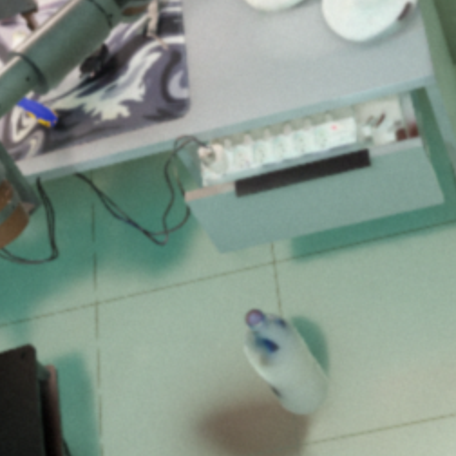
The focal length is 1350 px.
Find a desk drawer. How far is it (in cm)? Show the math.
Pixel: (303, 210)
Opposite edges: (188, 206), (426, 146)
Apparent size = √((426 - 188)² + (206 - 146)²) = 245 px
Actual size ≈ 35.8 cm
Distance = focal length · actual size / apparent size = 1350 · 35.8 / 245 = 197.3 cm
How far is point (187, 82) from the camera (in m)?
2.030
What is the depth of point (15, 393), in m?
2.275
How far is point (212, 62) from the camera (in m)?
2.039
